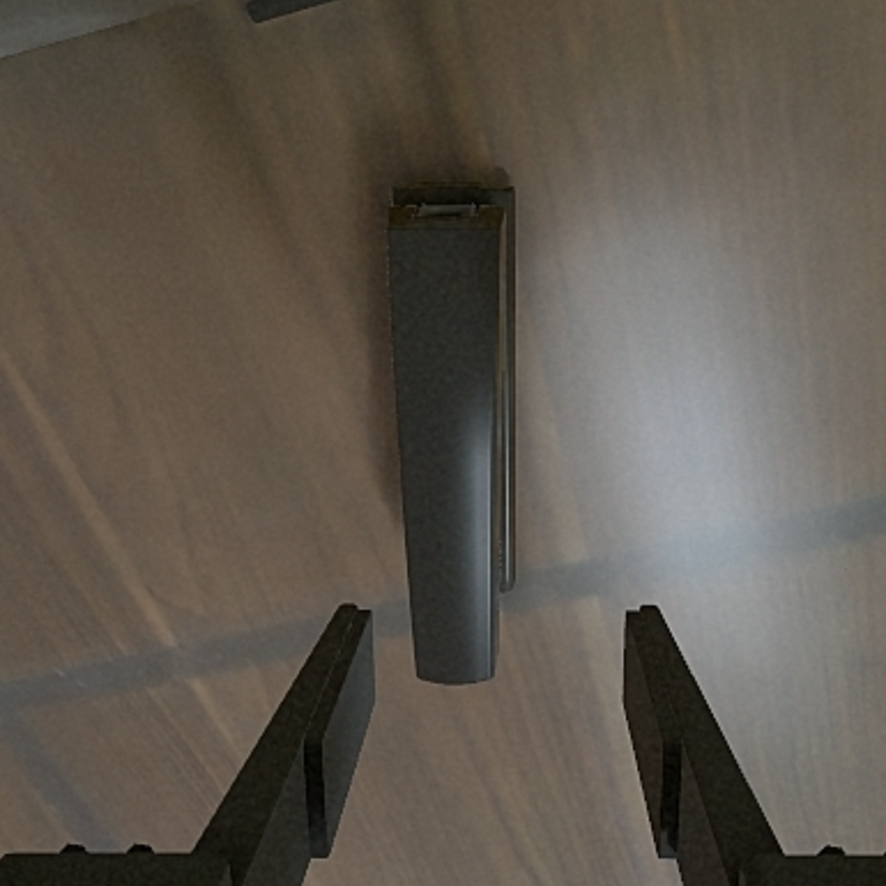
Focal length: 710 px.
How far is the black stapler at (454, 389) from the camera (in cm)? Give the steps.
Actual size ≈ 15.6 cm
Edge pixels: (454, 182), (454, 685)
Size in the image = 685 - 182 = 503 px
Distance = focal length * actual size / size in the image = 710 * 15.6 / 503 = 22.0 cm
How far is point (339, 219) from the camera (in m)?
0.224
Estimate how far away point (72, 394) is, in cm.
24.9
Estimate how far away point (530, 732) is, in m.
0.320
